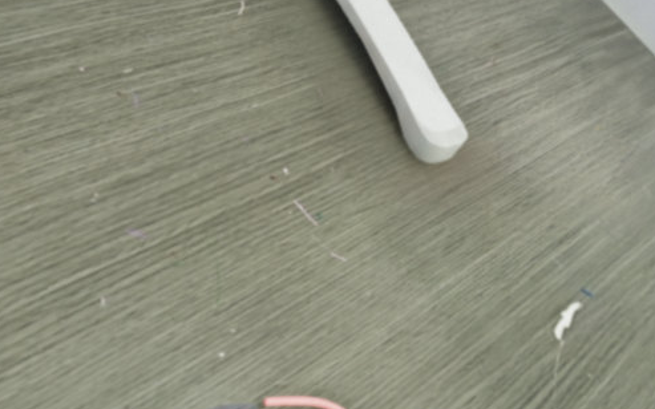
What's the range from the camera to the point at <453, 389>? Tell me briefly. The camera is 32.5 cm from the point at <453, 389>.
Determine the distance from the point at <144, 109> to the thin pink wire hanger located at <298, 403>. Tell me briefly. Best guess: 15.5 cm.
farther from camera: the point at <456, 290> than the thin pink wire hanger located at <298, 403>? Yes or no? Yes.
Give me the range from the camera to the point at <432, 332>. Tell me briefly. The depth is 33.8 cm.
